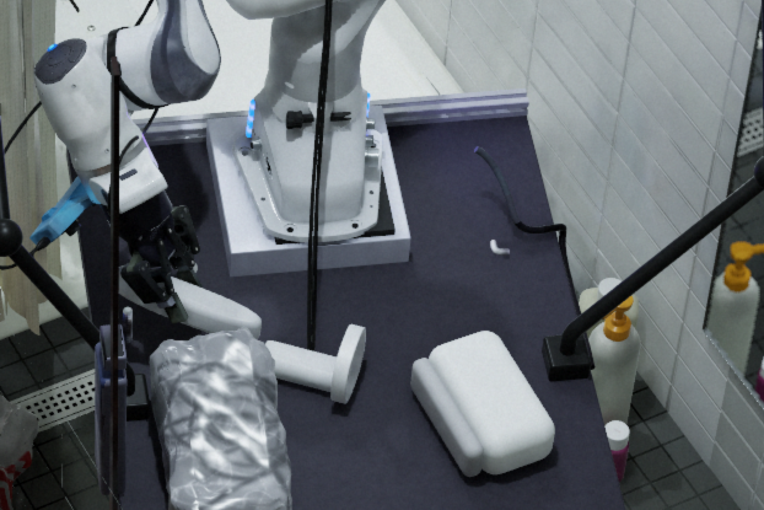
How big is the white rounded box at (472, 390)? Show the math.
Actual size ≈ 17.5 cm
Edges: (444, 343), (519, 466)
Size in pixels = sqrt((519 - 444)^2 + (466 - 343)^2) = 144 px
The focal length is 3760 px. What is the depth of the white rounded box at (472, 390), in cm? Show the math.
Distance from the camera = focal length * actual size / size in pixels = 3760 * 17.5 / 144 = 456.9 cm
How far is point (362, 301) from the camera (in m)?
4.539
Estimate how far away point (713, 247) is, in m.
5.259
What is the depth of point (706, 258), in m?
5.289
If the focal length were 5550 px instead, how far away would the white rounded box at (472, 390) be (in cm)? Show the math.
Distance from the camera = focal length * actual size / size in pixels = 5550 * 17.5 / 144 = 674.5 cm
